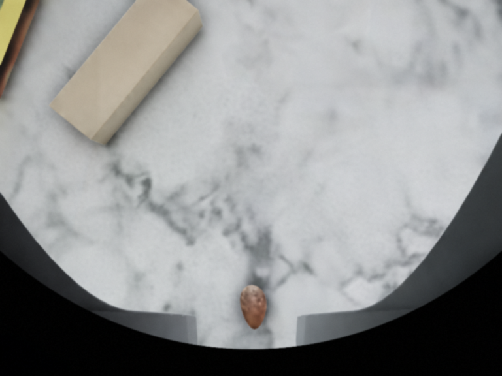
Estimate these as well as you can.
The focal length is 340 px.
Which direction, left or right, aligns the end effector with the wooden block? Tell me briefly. Left, as far as I can tell.
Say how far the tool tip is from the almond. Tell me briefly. About 3.8 cm.
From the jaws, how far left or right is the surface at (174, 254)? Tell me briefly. Approximately 3.5 cm left.
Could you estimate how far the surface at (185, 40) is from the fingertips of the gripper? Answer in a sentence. It's 12.9 cm.
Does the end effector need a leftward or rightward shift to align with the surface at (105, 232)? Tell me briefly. Left!
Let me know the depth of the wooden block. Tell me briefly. Roughly 15.1 cm.
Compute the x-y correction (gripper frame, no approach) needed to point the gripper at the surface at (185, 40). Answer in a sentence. It's 2.9 cm left and 9.4 cm up.
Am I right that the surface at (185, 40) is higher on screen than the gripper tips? Yes.
